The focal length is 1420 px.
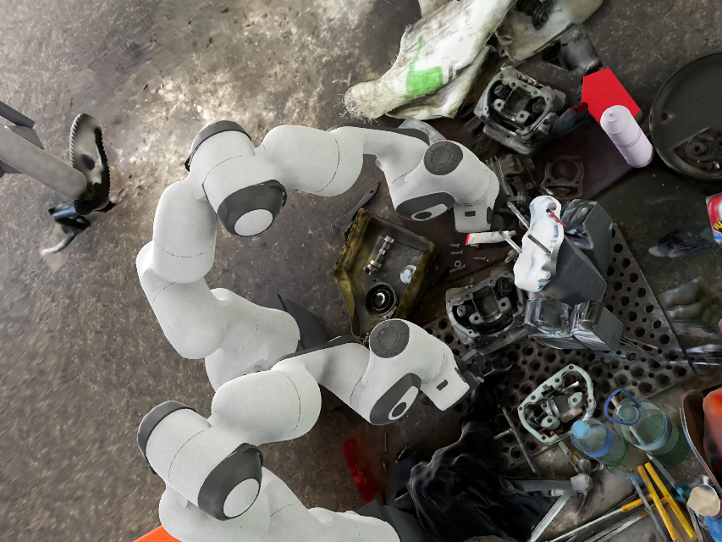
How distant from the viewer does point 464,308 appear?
2.789 meters

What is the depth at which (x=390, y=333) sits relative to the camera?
7.675 ft

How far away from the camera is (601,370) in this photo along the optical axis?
8.956ft

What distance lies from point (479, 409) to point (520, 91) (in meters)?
0.658

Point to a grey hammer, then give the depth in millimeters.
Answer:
[570, 487], 2662 millimeters

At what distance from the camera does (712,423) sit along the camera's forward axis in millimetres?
2414

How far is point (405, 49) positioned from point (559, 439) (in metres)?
0.939

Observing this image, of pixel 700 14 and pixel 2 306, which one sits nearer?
pixel 700 14

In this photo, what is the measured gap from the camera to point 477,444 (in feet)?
8.964

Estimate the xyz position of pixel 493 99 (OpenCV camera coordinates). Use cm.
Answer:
(27.3, -35.4, 293.8)

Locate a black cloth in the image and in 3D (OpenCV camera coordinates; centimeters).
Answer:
(473, 502), at (21.2, 43.7, 268.5)

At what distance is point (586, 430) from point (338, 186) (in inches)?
23.83

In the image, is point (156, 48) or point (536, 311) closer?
point (536, 311)

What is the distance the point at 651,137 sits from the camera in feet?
9.195

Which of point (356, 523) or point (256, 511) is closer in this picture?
point (256, 511)

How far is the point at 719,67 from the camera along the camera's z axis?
2806 mm

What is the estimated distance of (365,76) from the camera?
3192 millimetres

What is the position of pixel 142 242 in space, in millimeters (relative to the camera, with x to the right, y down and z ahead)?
(-514, -67, 3339)

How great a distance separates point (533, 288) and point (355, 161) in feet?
1.283
